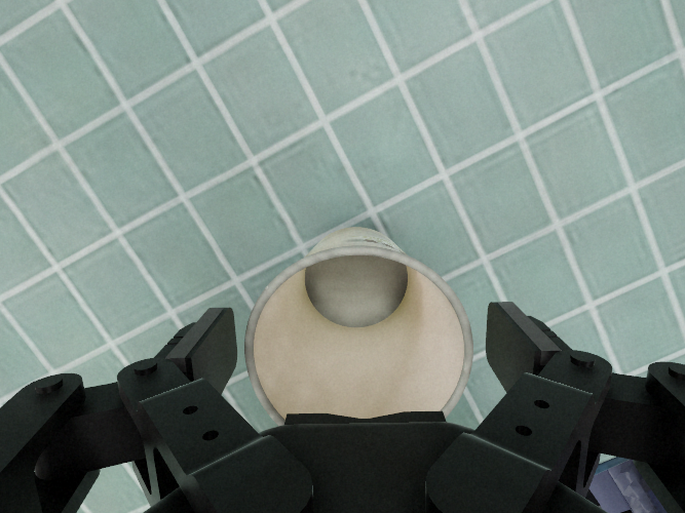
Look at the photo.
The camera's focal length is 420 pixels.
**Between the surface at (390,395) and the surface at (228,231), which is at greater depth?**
the surface at (228,231)

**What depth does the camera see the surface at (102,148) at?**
0.198 m

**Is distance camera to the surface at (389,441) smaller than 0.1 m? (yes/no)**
yes

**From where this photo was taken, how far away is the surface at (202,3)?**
0.182 m

